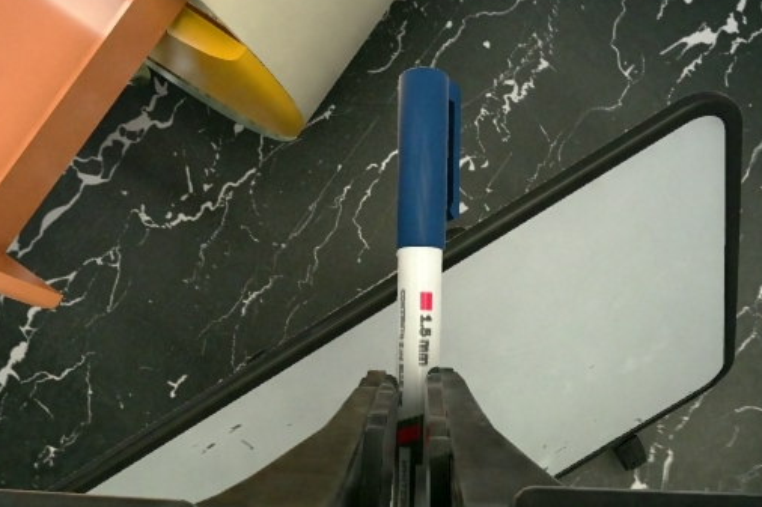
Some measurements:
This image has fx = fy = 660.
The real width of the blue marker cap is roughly 0.6 inches.
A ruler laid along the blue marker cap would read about 1.6 inches.
